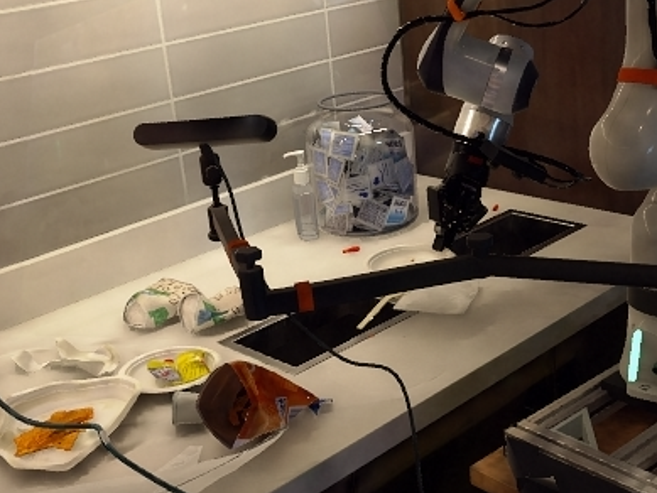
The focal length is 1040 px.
Operator: Which sits further from the lens, the patterned paper cup at pixel (x=141, y=304) or the orange snack pack at pixel (x=223, y=382)?
Robot: The patterned paper cup.
Operator: Which sits further from the lens, the spot at pixel (x=446, y=105) or the spot at pixel (x=26, y=304)?
Robot: The spot at pixel (x=446, y=105).
Operator: Which sits further from the lens, the spot at pixel (x=237, y=238) or the spot at pixel (x=313, y=86)?
Robot: The spot at pixel (x=313, y=86).
Operator: Which sits further from the lens, the spot at pixel (x=656, y=68) or the spot at pixel (x=284, y=211)?
Robot: The spot at pixel (x=284, y=211).
Operator: Please report the distance between the lens and the spot at pixel (x=600, y=242).
Robot: 1.90 metres.
Operator: Now find how far the patterned paper cup at pixel (x=141, y=304) is from the spot at pixel (x=656, y=68).
Robot: 0.90 metres.
Operator: Judging from the image, how far is the orange snack pack at pixel (x=223, y=382) from the spot at pixel (x=600, y=242)?
Robot: 0.86 metres.
Operator: Please give distance of the spot at pixel (x=284, y=211) from the spot at pixel (x=446, y=105).
Robot: 0.44 metres.
